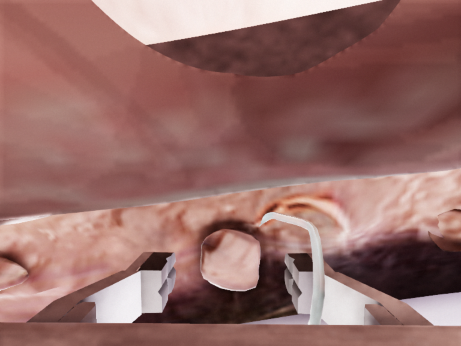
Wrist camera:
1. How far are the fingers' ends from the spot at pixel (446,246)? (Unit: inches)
4.6 inches
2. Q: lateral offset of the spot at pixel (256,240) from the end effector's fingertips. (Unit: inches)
0.6 inches to the right
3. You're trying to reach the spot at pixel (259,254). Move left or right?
right
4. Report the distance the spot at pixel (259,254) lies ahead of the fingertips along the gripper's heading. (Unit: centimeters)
0.8 centimeters
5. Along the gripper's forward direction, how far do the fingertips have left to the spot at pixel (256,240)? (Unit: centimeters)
0.7 centimeters
